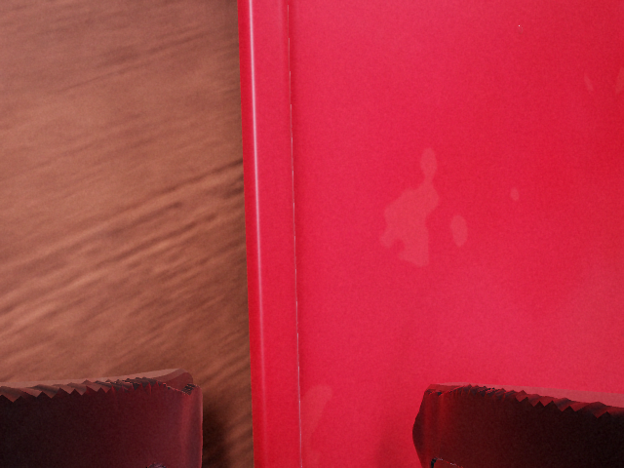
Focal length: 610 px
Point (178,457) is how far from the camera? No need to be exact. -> Somewhere near 7 cm.
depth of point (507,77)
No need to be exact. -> Looks like 16 cm.
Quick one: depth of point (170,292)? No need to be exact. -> I'd estimate 11 cm.
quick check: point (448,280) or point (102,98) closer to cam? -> Point (102,98) is nearer the lens.
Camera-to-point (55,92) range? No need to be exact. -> Estimated at 10 cm.
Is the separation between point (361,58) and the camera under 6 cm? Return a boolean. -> False
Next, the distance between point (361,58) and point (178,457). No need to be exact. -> Best guess: 9 cm.
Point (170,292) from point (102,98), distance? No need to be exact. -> About 4 cm.
